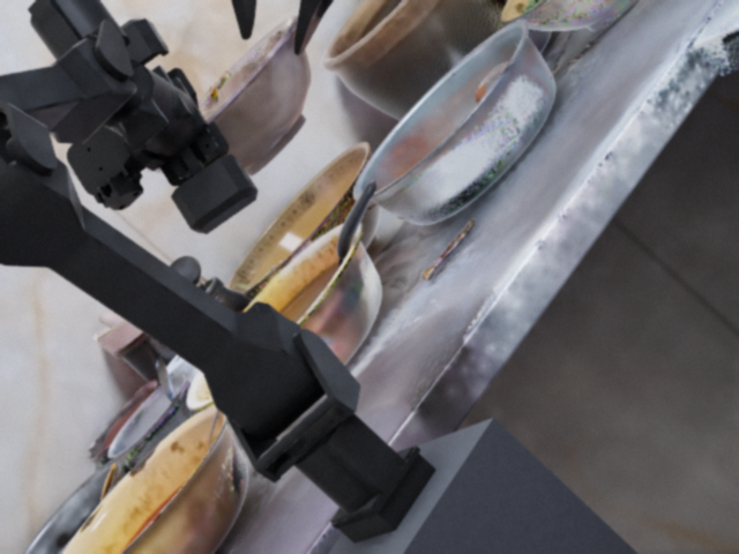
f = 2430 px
Q: Let me know the depth of the black handled ladle seen at (349, 234). [meters] A rough figure will do.
A: Approx. 2.1 metres
Q: Let me know the depth of pixel (45, 525). [meters] A rough figure will do.
A: Approx. 2.4 metres
Q: Let me know the depth of pixel (350, 532). [meters] A rough figure will do.
A: Approx. 1.8 metres
Q: Let me know the depth of pixel (89, 241). [meters] A rough figure will do.
A: Approx. 1.6 metres
Q: Let me know the depth of pixel (104, 342). [meters] A rough figure will do.
A: Approx. 2.4 metres
Q: Let me know the depth of pixel (126, 277). [meters] A rough figure will do.
A: Approx. 1.7 metres
